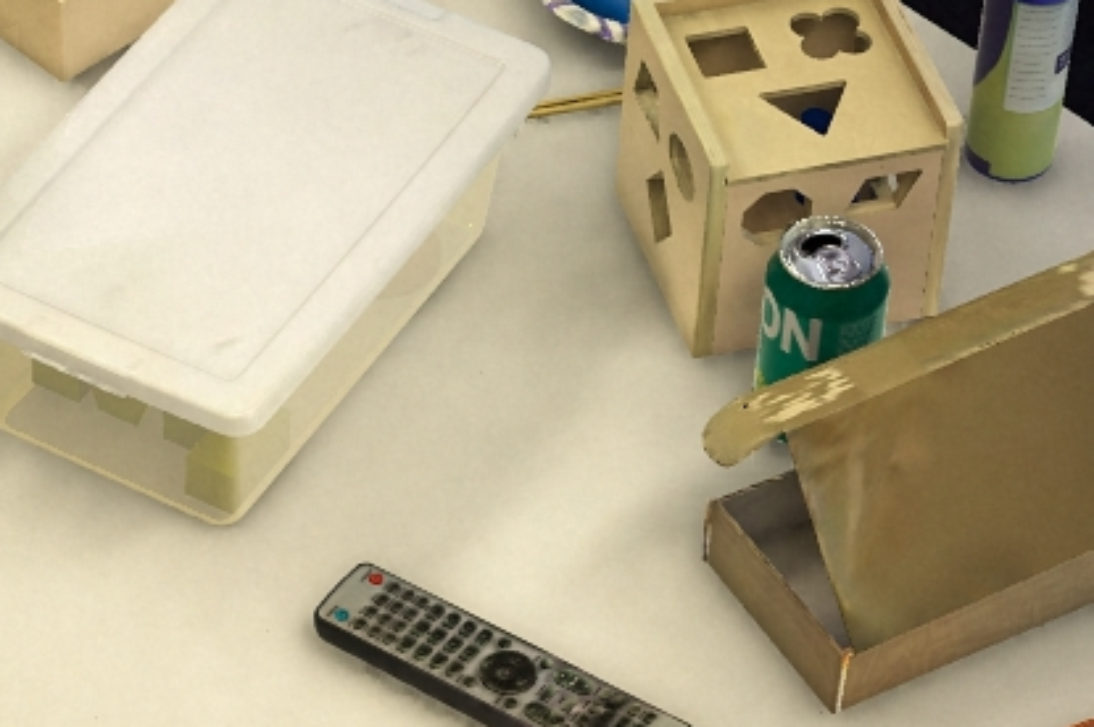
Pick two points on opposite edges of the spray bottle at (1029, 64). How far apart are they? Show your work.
True span ≈ 5.0 cm
Opposite edges: (975, 57), (1067, 70)
Span in the image = √((1067 − 975)² + (70 − 57)²) = 93 px
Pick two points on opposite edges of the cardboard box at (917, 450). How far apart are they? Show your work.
True span ≈ 16.6 cm
Opposite edges: (872, 342), (997, 642)
Span in the image = √((997 − 872)² + (642 − 342)²) = 325 px
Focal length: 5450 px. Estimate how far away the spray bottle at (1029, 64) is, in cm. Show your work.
Depth = focal length × true span / span in the image = 5450 × 5.0 / 93 = 293.0 cm
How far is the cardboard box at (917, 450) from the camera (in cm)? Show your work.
Depth = focal length × true span / span in the image = 5450 × 16.6 / 325 = 278.4 cm
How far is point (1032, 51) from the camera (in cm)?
296.1
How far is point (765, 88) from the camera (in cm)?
288.8
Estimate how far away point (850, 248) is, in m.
2.817
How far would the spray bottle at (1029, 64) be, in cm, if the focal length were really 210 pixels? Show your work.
Depth = focal length × true span / span in the image = 210 × 5.0 / 93 = 11.3 cm
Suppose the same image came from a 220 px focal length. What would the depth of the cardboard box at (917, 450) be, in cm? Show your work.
Depth = focal length × true span / span in the image = 220 × 16.6 / 325 = 11.2 cm
